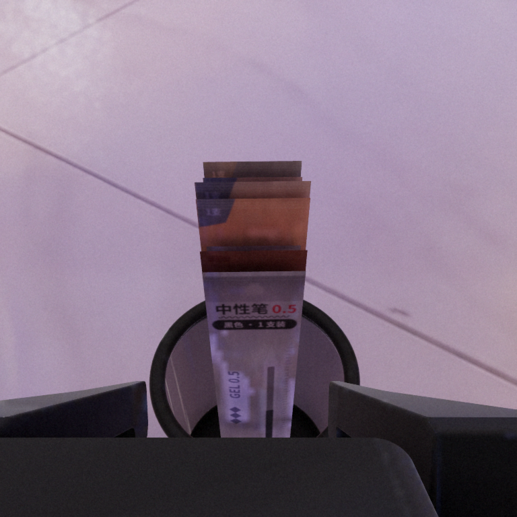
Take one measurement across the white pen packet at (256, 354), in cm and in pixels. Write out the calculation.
Real span: about 3.1 cm
Edges: (211, 354), (298, 354)
Apparent span = 298 - 211 = 87 px
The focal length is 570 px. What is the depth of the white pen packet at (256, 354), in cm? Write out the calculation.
Distance = focal length * real span / apparent span = 570 * 3.1 / 87 = 20.3 cm
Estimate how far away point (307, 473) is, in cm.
6.3
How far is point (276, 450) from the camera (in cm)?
6.7
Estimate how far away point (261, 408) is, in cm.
23.2
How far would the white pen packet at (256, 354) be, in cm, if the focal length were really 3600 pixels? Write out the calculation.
Distance = focal length * real span / apparent span = 3600 * 3.1 / 87 = 128.3 cm
